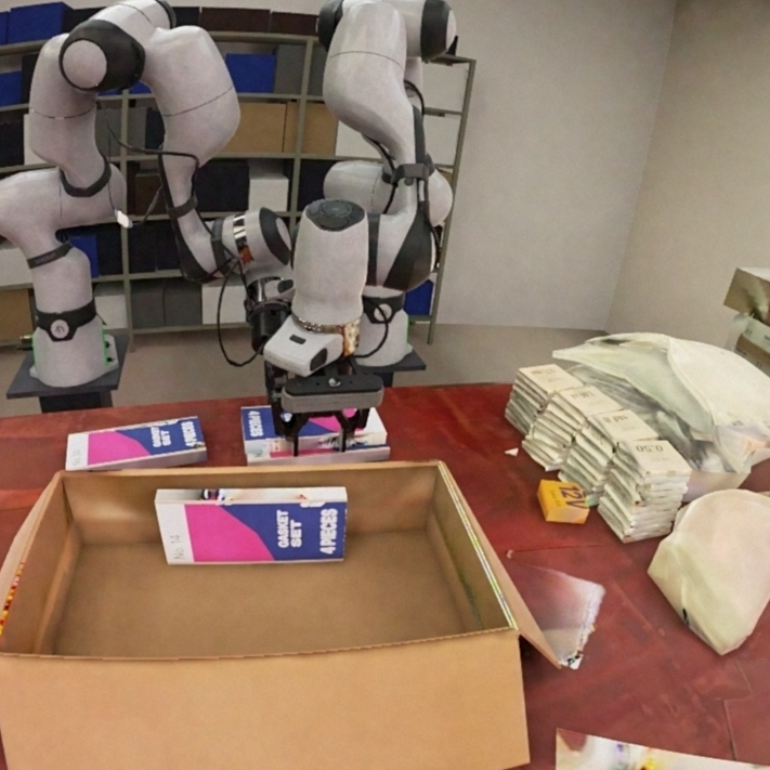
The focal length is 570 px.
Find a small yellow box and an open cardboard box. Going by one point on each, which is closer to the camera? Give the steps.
Small yellow box: pixel (557, 495), depth ≈ 80.3 cm
Open cardboard box: pixel (220, 722), depth ≈ 38.4 cm
Comparison: 38.4 < 80.3
Closer: open cardboard box
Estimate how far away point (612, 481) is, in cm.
81.3
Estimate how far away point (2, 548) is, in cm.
56.7
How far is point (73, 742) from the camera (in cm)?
34.2
